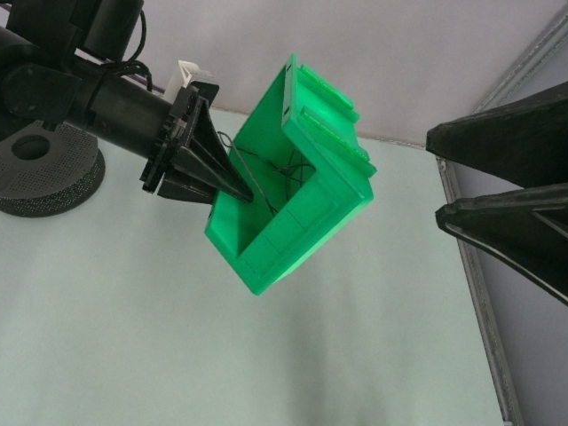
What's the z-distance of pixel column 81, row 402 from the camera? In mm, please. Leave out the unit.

485

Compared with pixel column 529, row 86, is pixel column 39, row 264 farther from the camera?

no

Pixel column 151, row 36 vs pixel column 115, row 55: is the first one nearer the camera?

no

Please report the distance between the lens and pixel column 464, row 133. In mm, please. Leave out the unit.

170

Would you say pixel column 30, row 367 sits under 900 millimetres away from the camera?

yes

